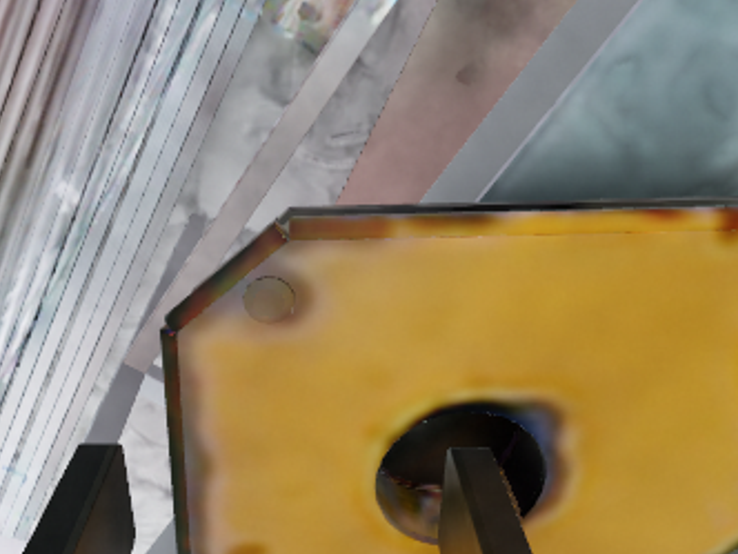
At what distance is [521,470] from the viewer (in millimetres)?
120

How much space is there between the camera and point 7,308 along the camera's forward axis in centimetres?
98.2

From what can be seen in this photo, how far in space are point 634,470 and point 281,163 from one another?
1.476 feet

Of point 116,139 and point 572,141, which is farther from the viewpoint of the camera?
point 116,139

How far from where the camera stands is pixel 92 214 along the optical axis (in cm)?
94.3

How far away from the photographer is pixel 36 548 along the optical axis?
0.259ft

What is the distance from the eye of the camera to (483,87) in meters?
0.510

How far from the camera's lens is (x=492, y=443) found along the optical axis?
0.127 m

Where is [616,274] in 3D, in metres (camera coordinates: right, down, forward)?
(0.034, 0.000, 0.096)

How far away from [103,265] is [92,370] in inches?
7.67

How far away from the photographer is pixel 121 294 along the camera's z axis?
99.7cm

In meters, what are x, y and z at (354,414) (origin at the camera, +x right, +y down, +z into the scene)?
(-0.003, 0.022, 0.101)

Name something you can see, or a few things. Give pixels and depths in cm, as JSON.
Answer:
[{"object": "yellow-orange welding magnet", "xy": [632, 401], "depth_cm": 10.5}]

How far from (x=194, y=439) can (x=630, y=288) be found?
0.227ft

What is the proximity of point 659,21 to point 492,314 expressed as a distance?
0.048 m

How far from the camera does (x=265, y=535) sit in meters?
0.109

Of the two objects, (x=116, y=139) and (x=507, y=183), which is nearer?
(x=507, y=183)
